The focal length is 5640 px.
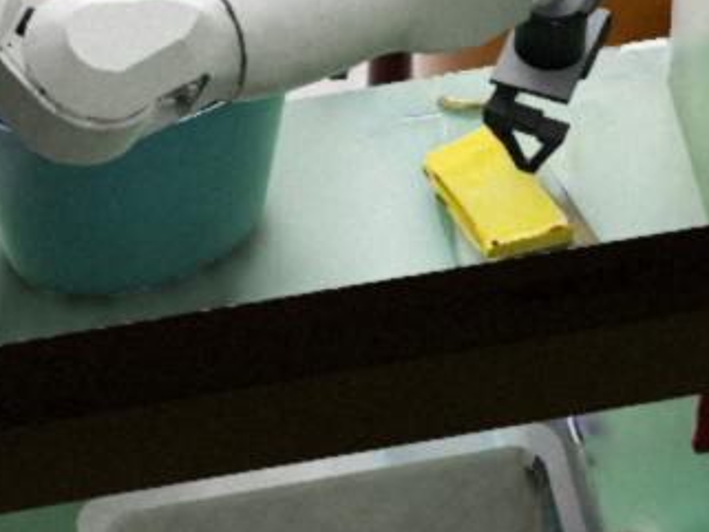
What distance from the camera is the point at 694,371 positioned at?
2.838m

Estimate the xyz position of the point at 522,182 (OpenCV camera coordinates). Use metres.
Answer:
(0.138, -0.069, 4.637)

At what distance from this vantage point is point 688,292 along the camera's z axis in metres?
2.798

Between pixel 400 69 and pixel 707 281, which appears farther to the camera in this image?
pixel 400 69

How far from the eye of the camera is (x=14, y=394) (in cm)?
276.5

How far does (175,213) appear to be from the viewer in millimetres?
4519

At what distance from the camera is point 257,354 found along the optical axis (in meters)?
2.777

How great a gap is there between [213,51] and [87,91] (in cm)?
11.4

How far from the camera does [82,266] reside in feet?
14.971

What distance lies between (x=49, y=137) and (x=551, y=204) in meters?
0.660

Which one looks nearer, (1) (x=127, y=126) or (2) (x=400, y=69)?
(1) (x=127, y=126)

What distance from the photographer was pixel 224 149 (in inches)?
175.80

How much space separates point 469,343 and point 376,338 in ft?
0.150

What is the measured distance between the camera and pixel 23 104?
4080 millimetres

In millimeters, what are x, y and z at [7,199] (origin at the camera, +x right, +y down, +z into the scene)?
(-277, -53, 4499)

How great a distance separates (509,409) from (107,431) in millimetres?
208
